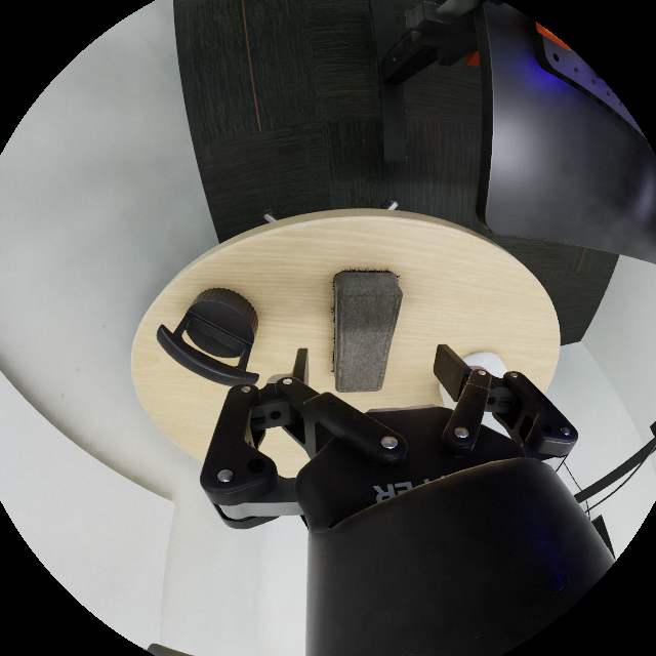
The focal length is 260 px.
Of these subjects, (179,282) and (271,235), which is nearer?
(271,235)

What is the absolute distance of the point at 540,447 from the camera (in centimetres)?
6.6

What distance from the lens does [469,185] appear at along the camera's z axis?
0.718 metres

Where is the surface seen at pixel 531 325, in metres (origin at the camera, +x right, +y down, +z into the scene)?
(0.247, -0.003, 0.242)

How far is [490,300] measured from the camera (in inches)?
8.66

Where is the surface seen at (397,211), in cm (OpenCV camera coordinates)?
(5.7, -9.5, 18.9)

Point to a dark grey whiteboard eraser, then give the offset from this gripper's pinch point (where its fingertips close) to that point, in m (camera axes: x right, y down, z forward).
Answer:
[361,338], offset (-0.002, -0.007, 0.039)

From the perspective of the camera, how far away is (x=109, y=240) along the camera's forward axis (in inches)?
13.01

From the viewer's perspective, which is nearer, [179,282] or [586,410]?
[179,282]

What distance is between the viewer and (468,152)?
64.0cm

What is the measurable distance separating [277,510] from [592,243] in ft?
1.137

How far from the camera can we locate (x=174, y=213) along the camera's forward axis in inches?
22.00

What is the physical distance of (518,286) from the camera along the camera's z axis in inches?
8.18

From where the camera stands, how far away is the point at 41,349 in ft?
0.614

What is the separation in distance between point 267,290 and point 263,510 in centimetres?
17.7

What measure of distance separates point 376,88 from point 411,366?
0.817 metres

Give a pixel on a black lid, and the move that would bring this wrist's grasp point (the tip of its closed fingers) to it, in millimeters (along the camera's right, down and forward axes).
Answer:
(234, 326), offset (-110, -17, 37)

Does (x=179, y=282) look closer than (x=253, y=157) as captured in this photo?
Yes

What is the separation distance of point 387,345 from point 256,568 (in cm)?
105.5
